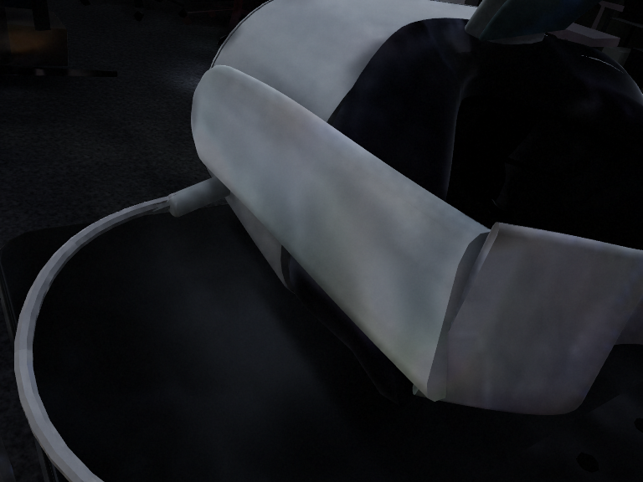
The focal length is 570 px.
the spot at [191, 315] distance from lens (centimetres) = 16.9
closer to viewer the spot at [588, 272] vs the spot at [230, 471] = spot at [588, 272]
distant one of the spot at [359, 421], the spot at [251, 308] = spot at [251, 308]
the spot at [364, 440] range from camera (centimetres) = 14.3
